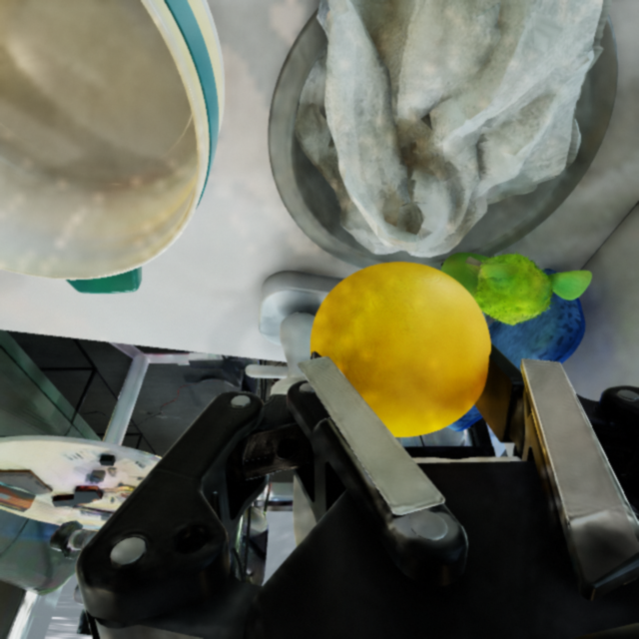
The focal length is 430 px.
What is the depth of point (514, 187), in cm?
21.0
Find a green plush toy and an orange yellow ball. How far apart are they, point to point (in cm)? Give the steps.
Green plush toy: at (508, 299), depth: about 21.5 cm
Orange yellow ball: at (405, 366), depth: about 12.7 cm
Gap across the image: about 7.4 cm
Depth gap = 21.5 - 12.7 = 8.8 cm
Distance = sqrt(gap across the image^2 + depth gap^2) = sqrt(7.4^2 + 8.8^2) = 11.5 cm
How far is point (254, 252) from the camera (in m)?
0.263
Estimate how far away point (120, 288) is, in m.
0.182
